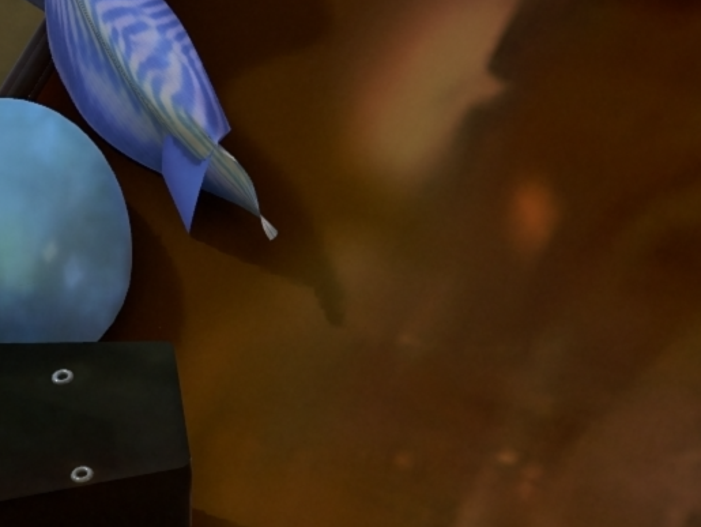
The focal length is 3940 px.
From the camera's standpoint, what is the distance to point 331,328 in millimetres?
995

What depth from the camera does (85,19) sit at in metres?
1.01

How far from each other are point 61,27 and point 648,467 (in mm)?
194

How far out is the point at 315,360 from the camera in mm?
989

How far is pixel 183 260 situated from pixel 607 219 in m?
0.11

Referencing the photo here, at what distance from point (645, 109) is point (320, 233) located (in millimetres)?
96

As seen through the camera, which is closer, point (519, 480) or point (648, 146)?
point (519, 480)

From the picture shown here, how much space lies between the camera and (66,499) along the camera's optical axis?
897 millimetres

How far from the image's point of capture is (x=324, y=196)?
40.13 inches

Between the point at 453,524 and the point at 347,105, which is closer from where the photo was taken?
the point at 453,524

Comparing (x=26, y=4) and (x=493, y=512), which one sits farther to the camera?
(x=26, y=4)

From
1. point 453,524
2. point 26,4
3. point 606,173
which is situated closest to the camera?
point 453,524

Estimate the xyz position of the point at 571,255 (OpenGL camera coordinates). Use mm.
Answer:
(57, 2, -1012)

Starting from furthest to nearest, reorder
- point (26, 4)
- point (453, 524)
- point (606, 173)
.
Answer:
point (26, 4) → point (606, 173) → point (453, 524)

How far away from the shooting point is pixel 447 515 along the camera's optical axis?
0.96 meters

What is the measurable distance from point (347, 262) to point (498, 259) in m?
0.04

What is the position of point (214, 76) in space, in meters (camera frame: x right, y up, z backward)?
(-0.036, 0.049, -1.041)

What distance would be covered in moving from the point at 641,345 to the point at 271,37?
0.14 meters

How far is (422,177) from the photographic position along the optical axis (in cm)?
102.4

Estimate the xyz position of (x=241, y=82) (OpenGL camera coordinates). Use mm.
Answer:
(-29, 48, -1040)

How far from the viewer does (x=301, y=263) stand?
1.01 m

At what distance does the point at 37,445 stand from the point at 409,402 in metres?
0.12

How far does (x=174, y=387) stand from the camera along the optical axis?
92.0 cm
